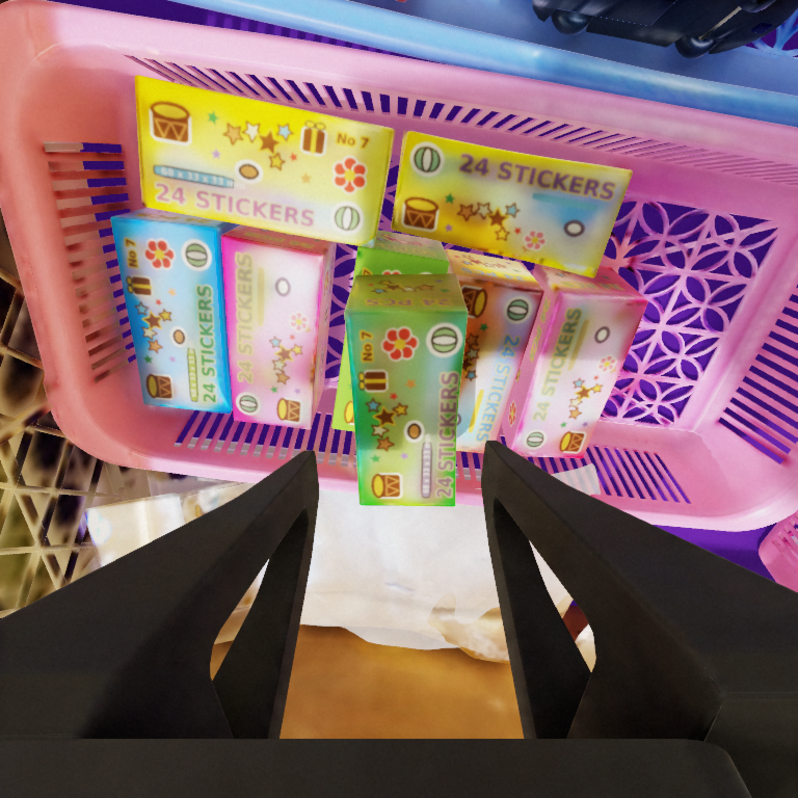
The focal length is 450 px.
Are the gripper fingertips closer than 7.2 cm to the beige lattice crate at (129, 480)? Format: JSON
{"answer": false}

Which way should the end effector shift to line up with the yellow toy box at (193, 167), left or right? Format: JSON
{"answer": "left"}

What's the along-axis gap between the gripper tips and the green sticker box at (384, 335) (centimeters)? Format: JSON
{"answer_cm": 1.6}

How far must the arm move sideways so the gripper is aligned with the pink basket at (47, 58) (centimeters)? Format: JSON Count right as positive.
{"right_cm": -8.2}

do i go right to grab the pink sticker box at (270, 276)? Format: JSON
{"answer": false}

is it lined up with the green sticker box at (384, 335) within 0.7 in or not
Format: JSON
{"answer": false}

